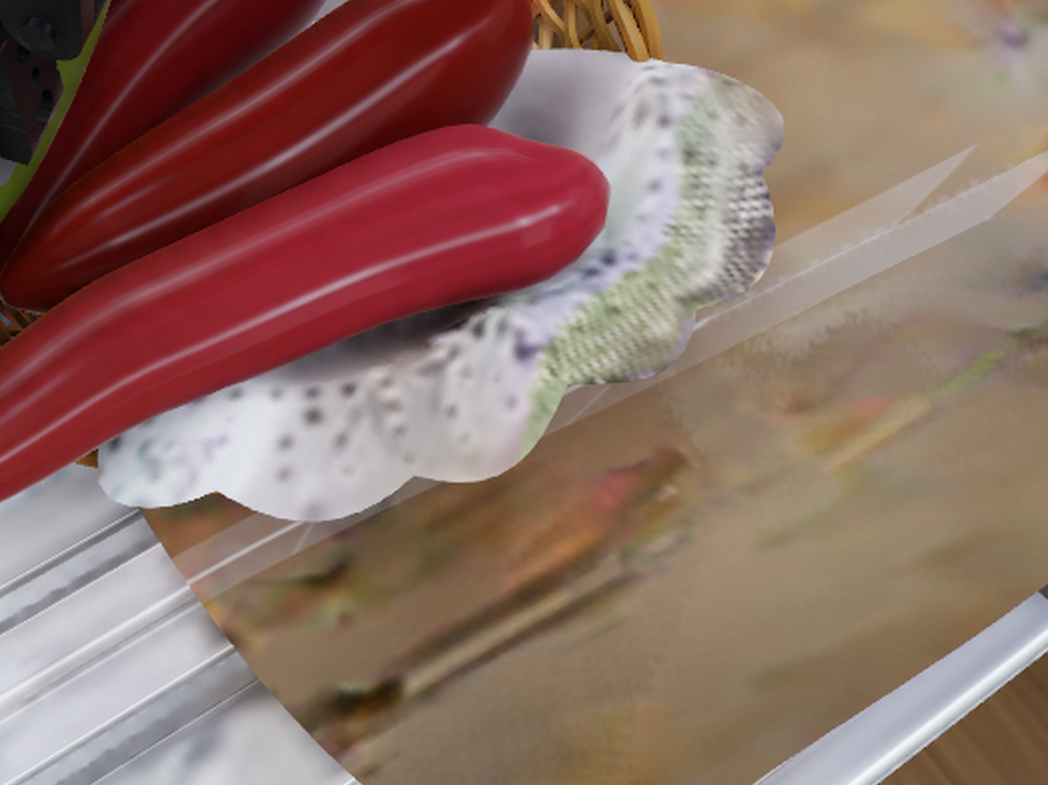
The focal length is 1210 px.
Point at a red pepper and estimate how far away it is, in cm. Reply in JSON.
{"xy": [77, 361], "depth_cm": 22.9}
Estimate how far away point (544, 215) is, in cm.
25.1
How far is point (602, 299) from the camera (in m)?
0.26
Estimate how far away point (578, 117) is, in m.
0.30
